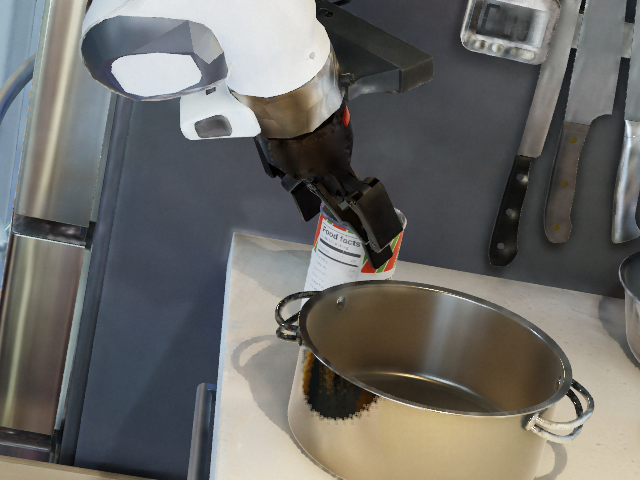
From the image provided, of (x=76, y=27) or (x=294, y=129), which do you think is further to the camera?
(x=76, y=27)

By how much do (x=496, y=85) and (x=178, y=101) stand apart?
294mm

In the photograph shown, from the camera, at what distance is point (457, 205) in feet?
5.869

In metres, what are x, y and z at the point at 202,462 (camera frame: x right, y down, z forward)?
(-0.097, 0.183, 1.552)

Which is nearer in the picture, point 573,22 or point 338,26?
point 338,26

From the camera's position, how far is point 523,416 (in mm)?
1398

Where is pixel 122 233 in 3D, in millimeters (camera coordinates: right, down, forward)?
(-188, -6, 1801)

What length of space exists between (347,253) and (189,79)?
25.0cm

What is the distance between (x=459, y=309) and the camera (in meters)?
1.560

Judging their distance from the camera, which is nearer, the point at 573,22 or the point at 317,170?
the point at 317,170

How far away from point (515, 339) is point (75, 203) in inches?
19.51

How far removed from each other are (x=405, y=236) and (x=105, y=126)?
0.303 metres

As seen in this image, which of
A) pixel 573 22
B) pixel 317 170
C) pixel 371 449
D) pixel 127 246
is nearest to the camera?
pixel 371 449

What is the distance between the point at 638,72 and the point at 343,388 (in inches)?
19.53

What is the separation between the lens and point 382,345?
61.93 inches

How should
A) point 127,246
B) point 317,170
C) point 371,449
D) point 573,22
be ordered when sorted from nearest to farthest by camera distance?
point 371,449
point 317,170
point 573,22
point 127,246

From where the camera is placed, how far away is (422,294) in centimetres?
155.9

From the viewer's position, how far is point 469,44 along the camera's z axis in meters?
1.684

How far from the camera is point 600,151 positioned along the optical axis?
5.796 feet

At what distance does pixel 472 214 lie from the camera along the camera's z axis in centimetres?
179.2

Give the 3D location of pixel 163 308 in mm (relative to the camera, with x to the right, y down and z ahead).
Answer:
(-152, 66, 1833)

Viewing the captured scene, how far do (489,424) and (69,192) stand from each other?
59.0 cm

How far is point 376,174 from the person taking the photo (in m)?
1.776
